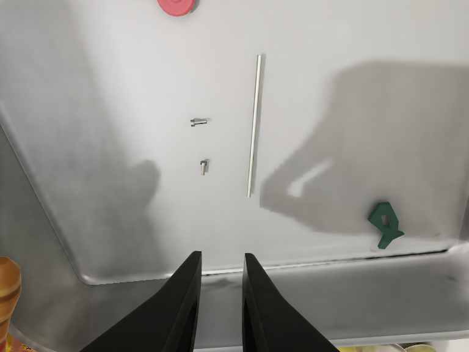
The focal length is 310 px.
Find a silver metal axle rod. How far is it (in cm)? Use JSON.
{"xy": [254, 124], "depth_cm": 12.6}
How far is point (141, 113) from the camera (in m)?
0.129
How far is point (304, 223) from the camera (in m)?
0.152
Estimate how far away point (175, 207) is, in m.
0.150
